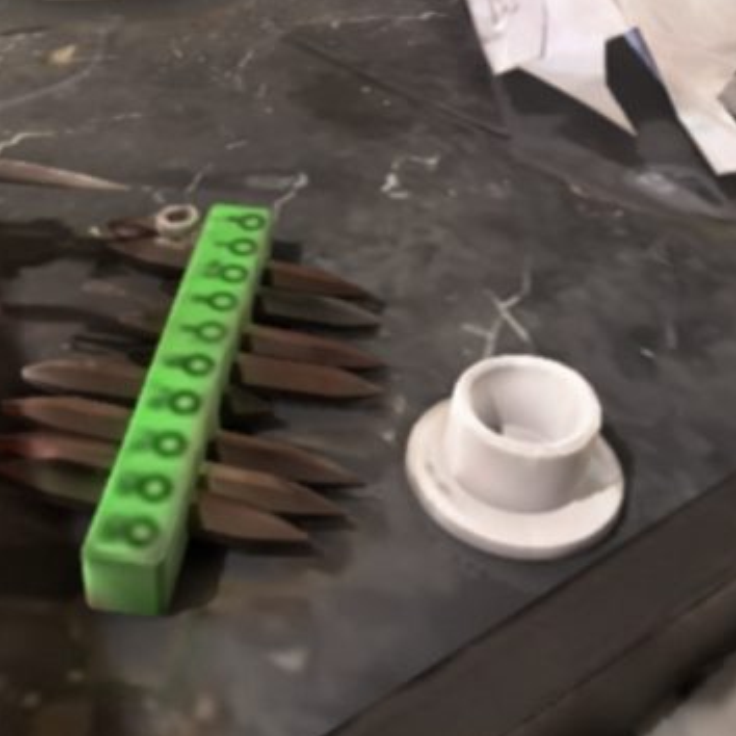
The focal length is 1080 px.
Quick check: width of the white cap at x=545, y=475?
=> about 2.7 centimeters
distance camera the green bit holder at x=104, y=418
=> about 15.9 centimeters
I want to know how far the white cap at x=545, y=475 is from the camera.
=> about 14.7 centimeters
